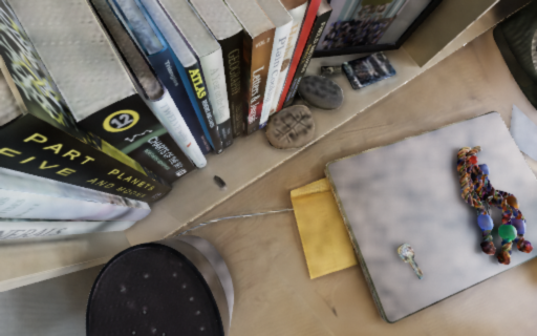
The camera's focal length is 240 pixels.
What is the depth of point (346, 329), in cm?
34.4
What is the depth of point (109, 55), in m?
0.164
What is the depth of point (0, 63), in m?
0.120
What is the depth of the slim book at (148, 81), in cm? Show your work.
Actual size ≈ 1.5 cm
Edges: (139, 88), (157, 76)
Size in the image = sqrt((157 - 139)^2 + (88 - 76)^2) = 22 px
Depth = focal length * actual size / size in the image = 240 * 1.5 / 22 = 16.4 cm
